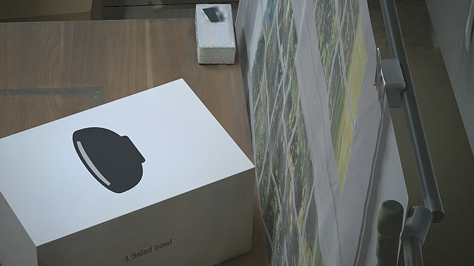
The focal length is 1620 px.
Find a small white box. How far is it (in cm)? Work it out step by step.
Position in the image: (211, 39)
Edges: (196, 35), (234, 32)
Size in pixels = √((234 − 196)² + (35 − 32)²) = 38 px
True size ≈ 7.5 cm
Depth = focal length × true size / size in pixels = 1620 × 7.5 / 38 = 319.7 cm
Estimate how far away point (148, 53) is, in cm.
318.3
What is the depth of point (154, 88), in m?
2.790
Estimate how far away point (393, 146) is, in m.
1.754
